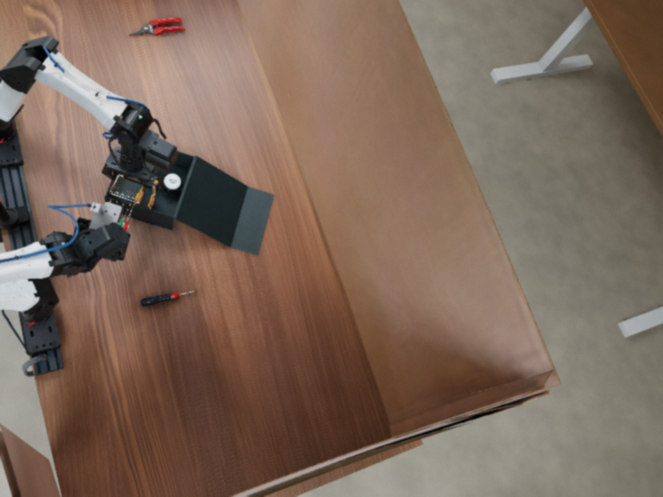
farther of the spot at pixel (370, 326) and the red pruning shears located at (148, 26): The red pruning shears located at (148, 26).
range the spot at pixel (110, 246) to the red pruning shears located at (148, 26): 2.9 ft.
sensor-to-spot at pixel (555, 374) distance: 3.2 ft.
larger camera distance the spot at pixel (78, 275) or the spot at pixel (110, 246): The spot at pixel (78, 275).
